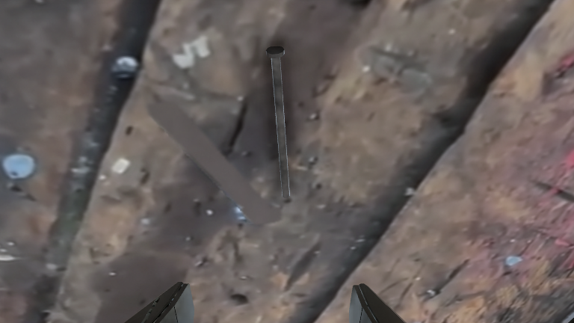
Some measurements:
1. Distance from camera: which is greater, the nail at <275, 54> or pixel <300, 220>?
Pixel <300, 220>.
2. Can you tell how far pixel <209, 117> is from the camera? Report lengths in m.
0.152 metres.
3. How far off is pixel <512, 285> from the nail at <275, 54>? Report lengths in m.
0.105 metres.
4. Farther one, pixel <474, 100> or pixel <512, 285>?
Pixel <512, 285>.
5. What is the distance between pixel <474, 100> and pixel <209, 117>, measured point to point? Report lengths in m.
0.062 metres.
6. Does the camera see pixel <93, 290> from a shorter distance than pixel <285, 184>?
No.
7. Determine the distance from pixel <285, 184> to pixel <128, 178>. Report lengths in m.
0.040 metres.
